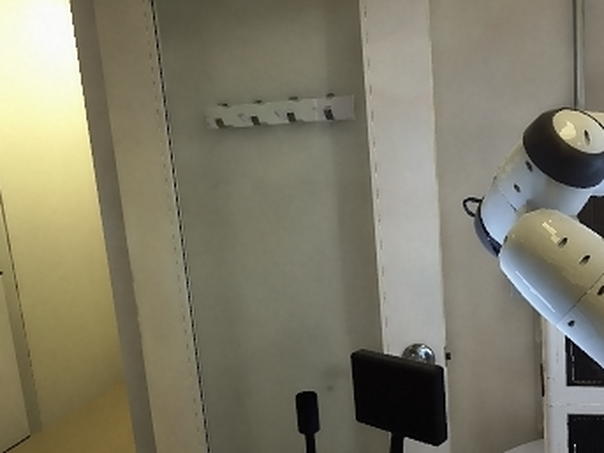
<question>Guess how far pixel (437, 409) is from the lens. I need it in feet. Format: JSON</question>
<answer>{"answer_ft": 2.4}</answer>
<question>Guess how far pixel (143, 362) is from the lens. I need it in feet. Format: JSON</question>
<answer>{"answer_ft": 7.0}</answer>
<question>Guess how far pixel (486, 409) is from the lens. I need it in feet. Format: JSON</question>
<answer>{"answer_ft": 6.2}</answer>
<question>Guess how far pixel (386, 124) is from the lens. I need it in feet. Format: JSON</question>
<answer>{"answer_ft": 5.6}</answer>
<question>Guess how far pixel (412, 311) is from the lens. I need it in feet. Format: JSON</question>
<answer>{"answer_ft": 5.7}</answer>
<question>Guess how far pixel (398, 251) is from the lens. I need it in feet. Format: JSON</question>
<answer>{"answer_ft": 5.7}</answer>
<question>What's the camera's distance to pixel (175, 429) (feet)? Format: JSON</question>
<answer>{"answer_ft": 6.8}</answer>
